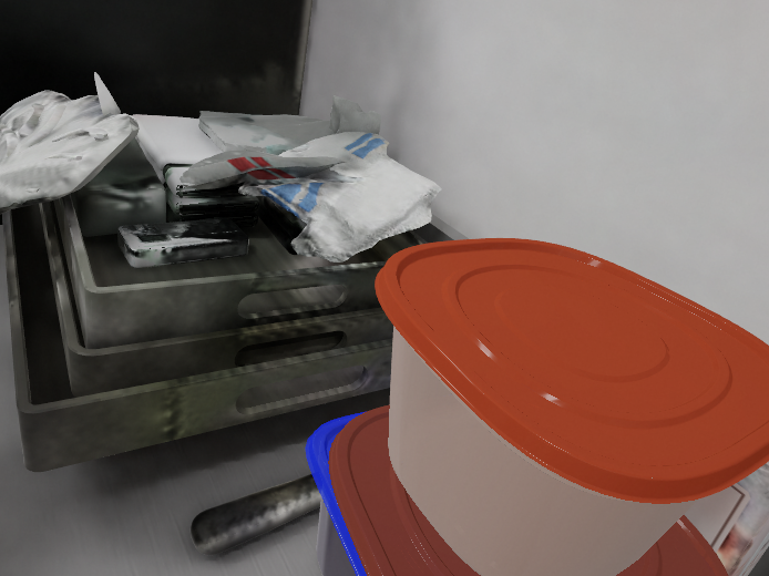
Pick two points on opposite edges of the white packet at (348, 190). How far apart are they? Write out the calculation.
Physical size ≈ 13.2 cm
Opposite edges: (268, 227), (404, 166)
Size in pixels = √((404 - 268)² + (227 - 166)²) = 149 px
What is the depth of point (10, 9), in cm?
57.4
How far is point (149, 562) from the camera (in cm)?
31.0
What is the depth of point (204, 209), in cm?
47.9
